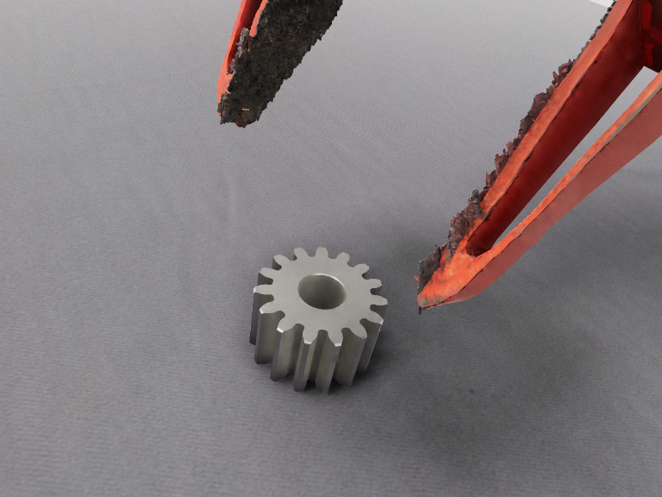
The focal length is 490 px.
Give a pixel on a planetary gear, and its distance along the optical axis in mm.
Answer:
[341, 311], 149 mm

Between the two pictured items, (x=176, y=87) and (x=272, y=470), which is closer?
(x=272, y=470)

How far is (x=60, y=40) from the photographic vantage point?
0.319 meters

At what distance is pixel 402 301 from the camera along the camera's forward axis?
0.192 m

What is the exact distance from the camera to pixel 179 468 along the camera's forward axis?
13.1cm

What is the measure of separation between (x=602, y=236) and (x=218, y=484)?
0.725 feet

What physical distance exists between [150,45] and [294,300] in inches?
10.55

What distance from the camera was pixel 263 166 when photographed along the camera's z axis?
0.813 feet

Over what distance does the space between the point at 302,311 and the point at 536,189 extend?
0.257 feet

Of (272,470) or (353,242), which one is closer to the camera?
(272,470)

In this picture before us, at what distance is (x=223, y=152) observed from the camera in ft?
0.826

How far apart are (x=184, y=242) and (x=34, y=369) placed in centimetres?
7.0

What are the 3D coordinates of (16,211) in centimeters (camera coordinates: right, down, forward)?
(-12.3, -1.4, 19.5)

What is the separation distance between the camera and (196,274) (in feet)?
0.607

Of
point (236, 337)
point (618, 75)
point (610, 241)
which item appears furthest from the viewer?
point (610, 241)

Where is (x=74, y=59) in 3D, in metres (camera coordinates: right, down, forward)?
(-0.155, -0.114, 0.301)

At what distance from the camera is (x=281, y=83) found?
134mm

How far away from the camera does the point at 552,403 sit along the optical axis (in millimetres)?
167
